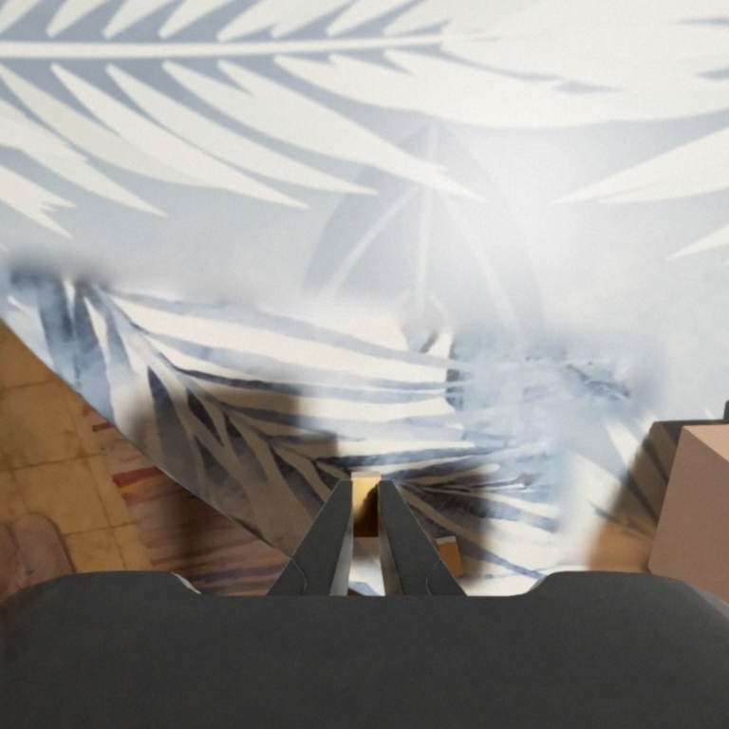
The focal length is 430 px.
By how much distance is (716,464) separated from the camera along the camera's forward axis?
16.8 centimetres

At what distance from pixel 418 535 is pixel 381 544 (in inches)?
0.66

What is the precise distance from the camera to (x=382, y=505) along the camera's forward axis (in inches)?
4.57

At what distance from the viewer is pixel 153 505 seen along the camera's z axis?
107.0 centimetres

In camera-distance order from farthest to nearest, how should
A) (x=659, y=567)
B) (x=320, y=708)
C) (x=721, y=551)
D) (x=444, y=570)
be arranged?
1. (x=659, y=567)
2. (x=721, y=551)
3. (x=444, y=570)
4. (x=320, y=708)

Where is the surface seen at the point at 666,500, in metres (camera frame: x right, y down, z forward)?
(0.139, 0.063, 0.199)

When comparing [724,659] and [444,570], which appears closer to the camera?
[724,659]

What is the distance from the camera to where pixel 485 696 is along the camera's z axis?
0.62 inches

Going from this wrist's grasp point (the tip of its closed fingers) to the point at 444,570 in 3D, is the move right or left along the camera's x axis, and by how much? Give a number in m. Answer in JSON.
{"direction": "right", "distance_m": 0.018}

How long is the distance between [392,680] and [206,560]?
125.9cm

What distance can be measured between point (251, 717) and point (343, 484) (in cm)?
11.3

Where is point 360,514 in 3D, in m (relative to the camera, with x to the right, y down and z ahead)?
(-0.001, 0.045, 0.130)

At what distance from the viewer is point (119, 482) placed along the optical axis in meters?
1.060

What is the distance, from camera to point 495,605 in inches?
0.81

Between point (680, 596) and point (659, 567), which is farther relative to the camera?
point (659, 567)

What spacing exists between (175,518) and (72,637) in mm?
1213

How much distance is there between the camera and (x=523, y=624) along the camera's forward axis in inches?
0.76

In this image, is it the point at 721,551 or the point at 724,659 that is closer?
the point at 724,659

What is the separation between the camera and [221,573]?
3.646 ft

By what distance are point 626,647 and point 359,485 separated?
0.113 m

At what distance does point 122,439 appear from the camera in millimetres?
1034

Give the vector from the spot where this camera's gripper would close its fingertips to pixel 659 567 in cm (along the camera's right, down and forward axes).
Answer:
(14.2, 5.8, 7.5)

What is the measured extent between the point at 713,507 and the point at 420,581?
0.150 m

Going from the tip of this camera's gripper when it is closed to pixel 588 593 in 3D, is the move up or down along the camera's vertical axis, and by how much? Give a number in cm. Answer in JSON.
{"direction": "up", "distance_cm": 2.8}

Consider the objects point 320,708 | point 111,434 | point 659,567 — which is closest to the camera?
point 320,708

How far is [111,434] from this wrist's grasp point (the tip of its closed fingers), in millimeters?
1090

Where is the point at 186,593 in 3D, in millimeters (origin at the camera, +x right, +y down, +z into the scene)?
(-9, 11, 21)
